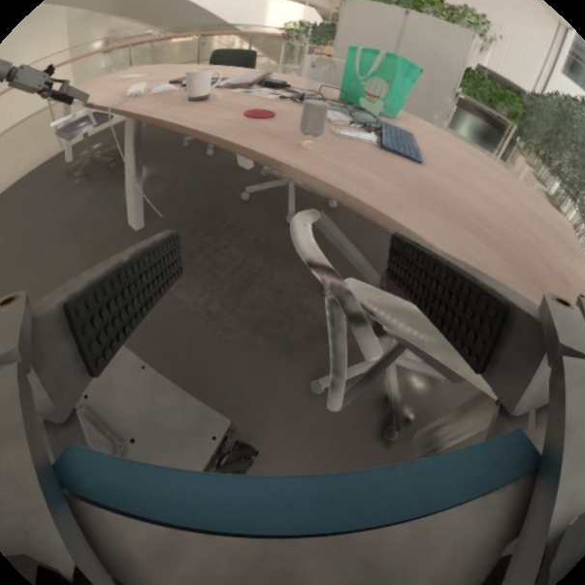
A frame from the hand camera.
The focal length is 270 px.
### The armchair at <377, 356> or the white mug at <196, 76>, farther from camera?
the white mug

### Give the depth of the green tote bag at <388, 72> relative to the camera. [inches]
approximately 26.5 inches

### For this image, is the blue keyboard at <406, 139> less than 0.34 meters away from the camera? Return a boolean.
false

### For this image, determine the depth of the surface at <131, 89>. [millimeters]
approximately 775 millimeters

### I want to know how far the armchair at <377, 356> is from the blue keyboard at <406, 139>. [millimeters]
approximately 661 millimeters

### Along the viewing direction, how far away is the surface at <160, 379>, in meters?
approximately 0.603 meters

